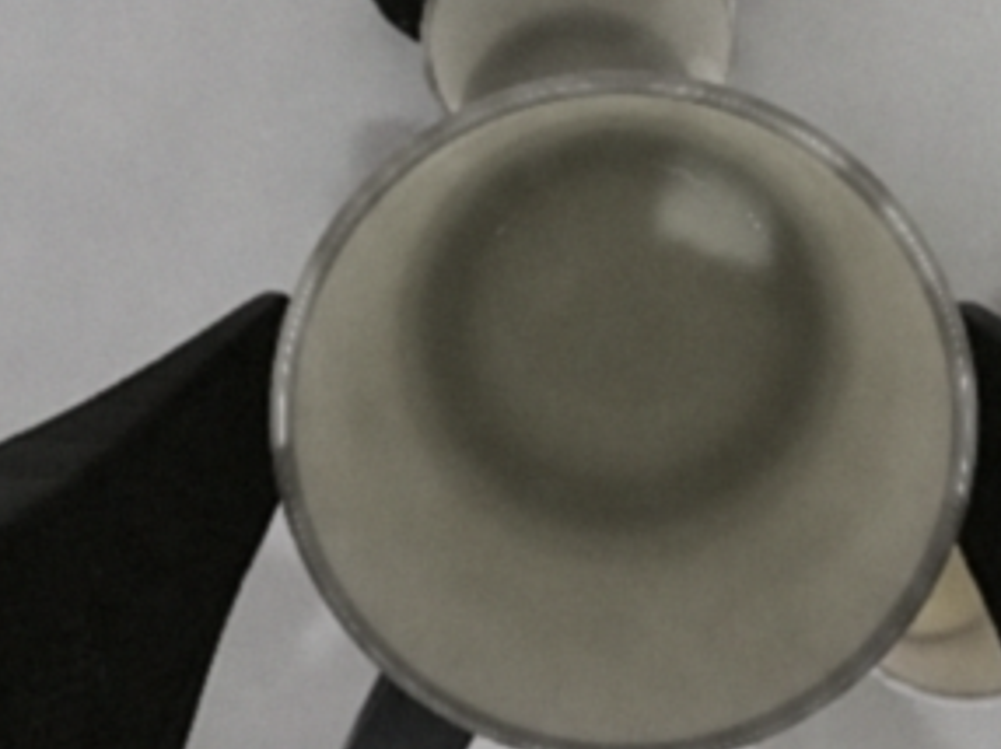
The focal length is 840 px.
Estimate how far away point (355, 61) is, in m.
0.31
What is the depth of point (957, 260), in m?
0.30
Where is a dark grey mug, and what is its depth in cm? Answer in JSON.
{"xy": [750, 362], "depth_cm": 17.5}
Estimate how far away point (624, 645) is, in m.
0.13
